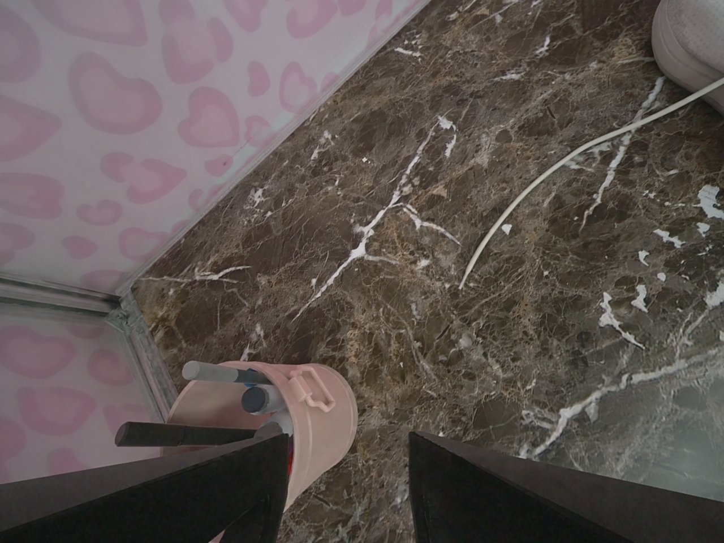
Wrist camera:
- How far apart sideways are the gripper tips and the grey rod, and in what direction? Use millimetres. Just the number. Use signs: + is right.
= -58
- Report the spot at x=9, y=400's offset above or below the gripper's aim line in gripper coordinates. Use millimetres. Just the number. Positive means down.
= 59
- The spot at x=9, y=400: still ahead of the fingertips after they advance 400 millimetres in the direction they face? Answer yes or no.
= no
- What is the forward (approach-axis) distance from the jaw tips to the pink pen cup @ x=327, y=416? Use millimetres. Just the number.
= 127
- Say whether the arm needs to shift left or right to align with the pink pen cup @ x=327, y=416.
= left
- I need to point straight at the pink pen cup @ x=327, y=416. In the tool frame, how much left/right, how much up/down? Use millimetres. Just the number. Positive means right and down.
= -20, 41
